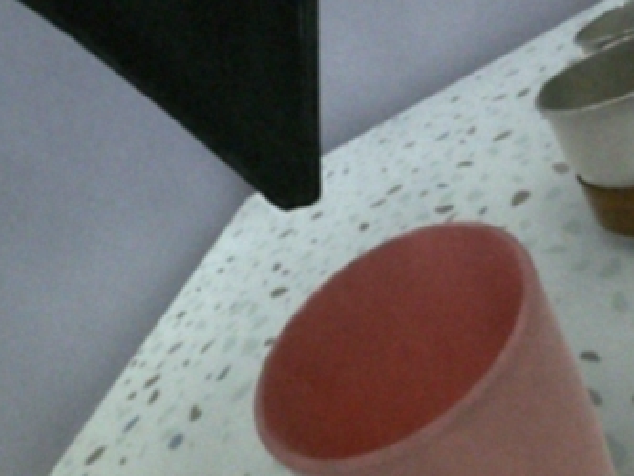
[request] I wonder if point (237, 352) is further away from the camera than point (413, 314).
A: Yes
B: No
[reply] A: Yes
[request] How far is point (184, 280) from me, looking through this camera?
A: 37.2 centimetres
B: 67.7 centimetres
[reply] B: 67.7 centimetres
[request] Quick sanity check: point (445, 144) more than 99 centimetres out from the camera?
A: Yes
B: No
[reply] B: No
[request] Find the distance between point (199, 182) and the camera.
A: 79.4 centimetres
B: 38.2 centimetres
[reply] A: 79.4 centimetres
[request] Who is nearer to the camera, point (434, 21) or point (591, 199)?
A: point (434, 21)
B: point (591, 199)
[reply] B: point (591, 199)
